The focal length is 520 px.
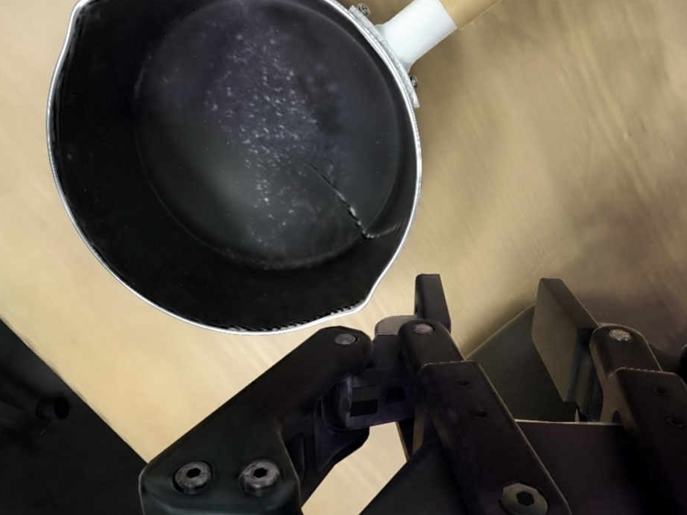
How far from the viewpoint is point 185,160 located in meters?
0.312

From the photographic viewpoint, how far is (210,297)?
0.289 meters

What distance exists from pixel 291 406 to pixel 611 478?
0.054 meters

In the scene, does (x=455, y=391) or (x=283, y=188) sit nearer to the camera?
(x=455, y=391)

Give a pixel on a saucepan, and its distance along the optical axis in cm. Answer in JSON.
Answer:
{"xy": [216, 141], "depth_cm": 30.7}

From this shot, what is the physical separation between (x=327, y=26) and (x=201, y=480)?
25.5 cm

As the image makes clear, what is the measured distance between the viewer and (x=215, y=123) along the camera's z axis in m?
0.303

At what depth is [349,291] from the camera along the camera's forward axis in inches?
10.58

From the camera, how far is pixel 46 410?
1.279 metres

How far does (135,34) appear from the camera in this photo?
0.263 metres

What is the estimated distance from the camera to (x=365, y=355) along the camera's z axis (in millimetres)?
113

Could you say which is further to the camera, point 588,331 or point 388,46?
point 388,46

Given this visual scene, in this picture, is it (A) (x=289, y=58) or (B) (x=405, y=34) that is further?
(A) (x=289, y=58)

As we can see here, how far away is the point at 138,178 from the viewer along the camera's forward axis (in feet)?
1.015

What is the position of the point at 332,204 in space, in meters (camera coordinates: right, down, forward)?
(-0.006, -0.031, 0.316)

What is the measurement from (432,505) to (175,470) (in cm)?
3.9

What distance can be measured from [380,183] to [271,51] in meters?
0.092

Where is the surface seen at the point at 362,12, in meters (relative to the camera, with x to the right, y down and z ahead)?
(0.008, -0.099, 0.217)
